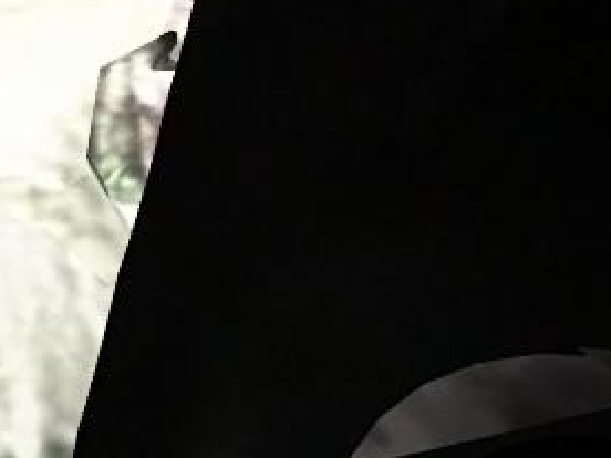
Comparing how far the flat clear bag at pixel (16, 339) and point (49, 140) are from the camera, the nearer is the flat clear bag at pixel (16, 339).
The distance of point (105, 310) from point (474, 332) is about 2 inches.
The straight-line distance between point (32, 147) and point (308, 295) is 2 inches.
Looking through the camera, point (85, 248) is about 3 inches away.
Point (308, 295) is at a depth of 2 inches.
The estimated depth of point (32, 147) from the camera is 3 inches.
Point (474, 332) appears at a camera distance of 3 inches.
